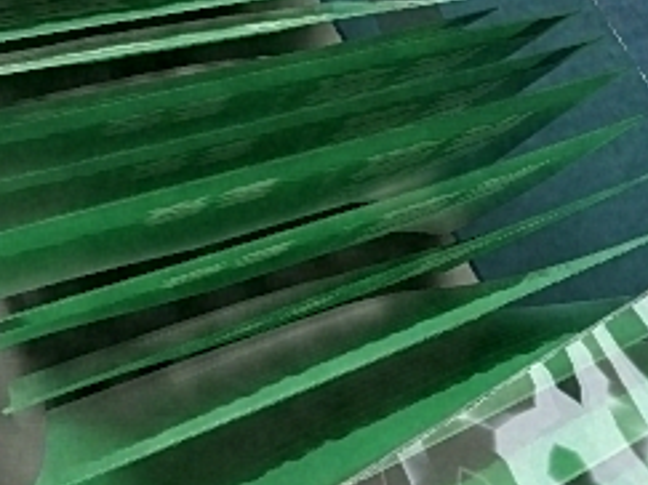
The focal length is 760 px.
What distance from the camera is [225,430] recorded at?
130 mm

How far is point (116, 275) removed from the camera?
0.574ft

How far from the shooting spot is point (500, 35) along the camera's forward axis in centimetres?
11.7

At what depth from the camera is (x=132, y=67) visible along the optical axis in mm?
195

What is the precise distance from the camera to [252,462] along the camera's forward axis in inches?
4.19

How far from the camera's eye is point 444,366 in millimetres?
116

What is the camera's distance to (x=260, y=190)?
107 millimetres
